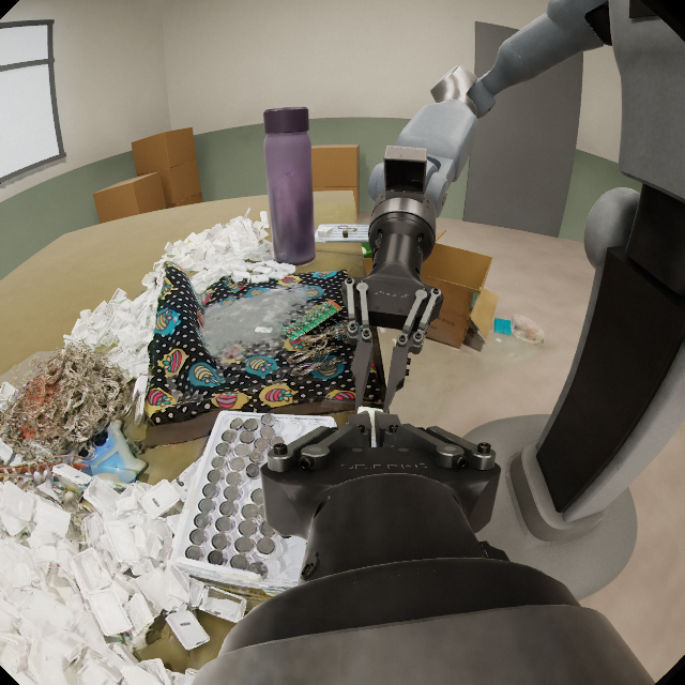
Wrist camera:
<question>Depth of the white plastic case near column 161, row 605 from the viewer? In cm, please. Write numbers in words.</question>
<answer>twelve centimetres</answer>
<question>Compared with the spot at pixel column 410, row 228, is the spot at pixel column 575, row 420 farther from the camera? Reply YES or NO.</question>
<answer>YES</answer>
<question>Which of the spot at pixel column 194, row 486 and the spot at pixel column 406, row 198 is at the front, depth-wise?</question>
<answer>the spot at pixel column 194, row 486</answer>
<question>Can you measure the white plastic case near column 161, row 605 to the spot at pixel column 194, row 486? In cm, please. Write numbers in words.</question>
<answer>nine centimetres</answer>
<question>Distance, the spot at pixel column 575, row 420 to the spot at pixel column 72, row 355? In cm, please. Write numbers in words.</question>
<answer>seventy-three centimetres</answer>
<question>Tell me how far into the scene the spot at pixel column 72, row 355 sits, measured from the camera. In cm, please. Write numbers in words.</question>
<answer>twenty-six centimetres</answer>
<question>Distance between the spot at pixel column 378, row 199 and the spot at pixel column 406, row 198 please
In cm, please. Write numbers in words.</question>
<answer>four centimetres</answer>
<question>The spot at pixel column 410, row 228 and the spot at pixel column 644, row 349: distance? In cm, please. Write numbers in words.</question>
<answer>thirty-two centimetres</answer>
